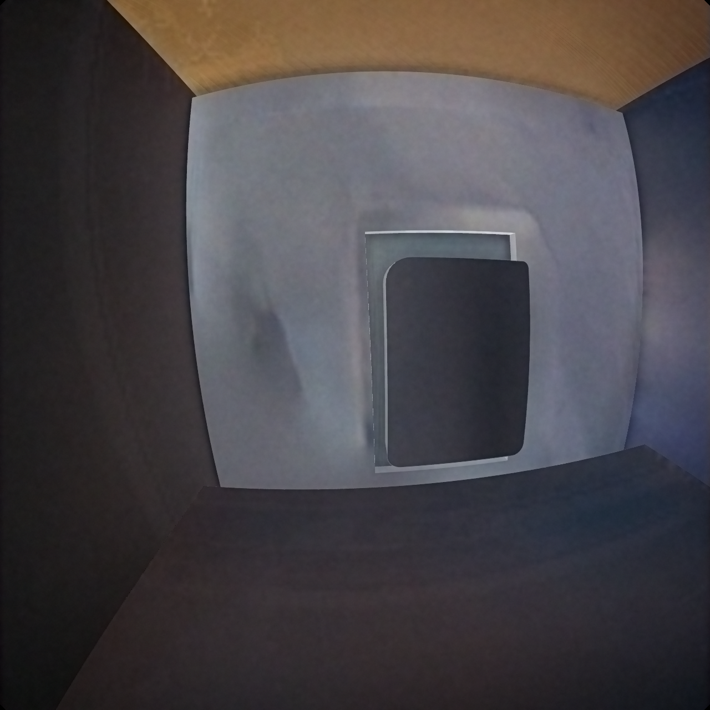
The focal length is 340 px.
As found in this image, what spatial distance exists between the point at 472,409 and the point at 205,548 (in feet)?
0.543

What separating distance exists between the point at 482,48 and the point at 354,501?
0.915 ft

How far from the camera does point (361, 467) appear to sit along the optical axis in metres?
0.215

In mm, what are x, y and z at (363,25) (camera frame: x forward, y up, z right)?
(124, 177, 5)

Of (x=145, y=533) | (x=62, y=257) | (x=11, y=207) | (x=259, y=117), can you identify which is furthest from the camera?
(x=259, y=117)

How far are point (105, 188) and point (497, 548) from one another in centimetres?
23.4

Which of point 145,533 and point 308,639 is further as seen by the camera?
point 145,533

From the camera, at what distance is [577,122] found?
16.7 centimetres

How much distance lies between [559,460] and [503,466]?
1.89 inches

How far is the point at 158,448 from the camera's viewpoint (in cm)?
15.0

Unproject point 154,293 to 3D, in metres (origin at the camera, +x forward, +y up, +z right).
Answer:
(0.154, 0.032, -0.103)

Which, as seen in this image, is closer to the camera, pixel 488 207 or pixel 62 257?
pixel 62 257

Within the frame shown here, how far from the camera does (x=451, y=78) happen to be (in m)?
0.165

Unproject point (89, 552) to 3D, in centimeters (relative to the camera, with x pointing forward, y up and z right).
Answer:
(8.5, -7.4, -9.9)

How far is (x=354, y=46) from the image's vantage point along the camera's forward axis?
144 millimetres

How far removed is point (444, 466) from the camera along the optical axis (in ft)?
0.711

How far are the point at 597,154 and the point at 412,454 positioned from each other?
246 mm

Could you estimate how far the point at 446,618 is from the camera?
97mm

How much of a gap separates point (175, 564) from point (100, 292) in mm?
125

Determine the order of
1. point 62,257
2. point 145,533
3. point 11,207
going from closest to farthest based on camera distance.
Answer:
point 11,207 → point 62,257 → point 145,533

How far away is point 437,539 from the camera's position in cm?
14.2

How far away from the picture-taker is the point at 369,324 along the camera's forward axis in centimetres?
19.8
